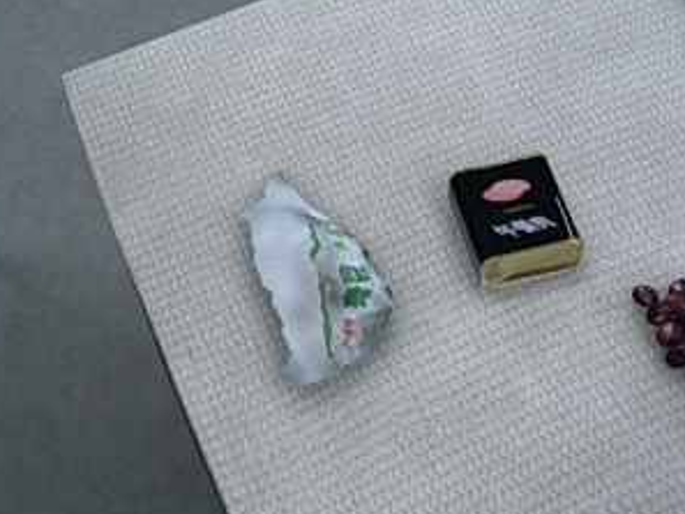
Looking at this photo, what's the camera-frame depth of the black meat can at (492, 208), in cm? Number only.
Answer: 104.8
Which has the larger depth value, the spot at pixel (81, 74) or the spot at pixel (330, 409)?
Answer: spot at pixel (81, 74)
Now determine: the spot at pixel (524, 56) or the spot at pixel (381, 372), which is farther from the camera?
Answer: spot at pixel (524, 56)
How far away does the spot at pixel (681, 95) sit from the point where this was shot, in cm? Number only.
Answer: 116.6
